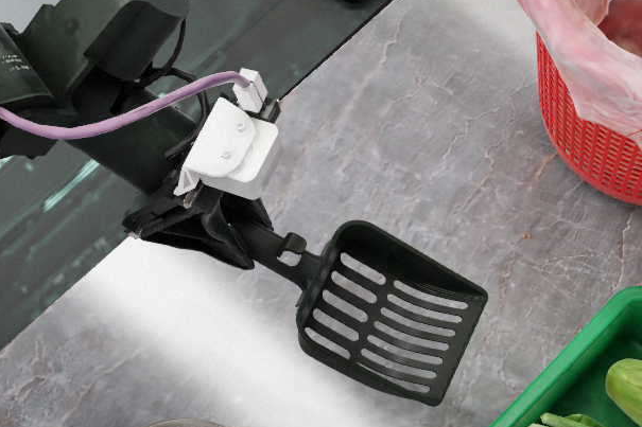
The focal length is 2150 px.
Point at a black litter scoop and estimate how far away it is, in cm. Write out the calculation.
Position in the image: (451, 285)
Edge pixels: (304, 351), (372, 223)
Size in pixels = sqrt((372 - 304)^2 + (351 - 223)^2) = 145 px
Real size ≈ 10.2 cm
Distance = focal length * real size / size in pixels = 2150 * 10.2 / 145 = 151.2 cm
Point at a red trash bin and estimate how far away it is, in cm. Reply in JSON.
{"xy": [630, 197], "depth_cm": 155.7}
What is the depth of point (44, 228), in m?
1.606
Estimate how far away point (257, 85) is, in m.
1.267
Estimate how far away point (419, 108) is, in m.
1.628
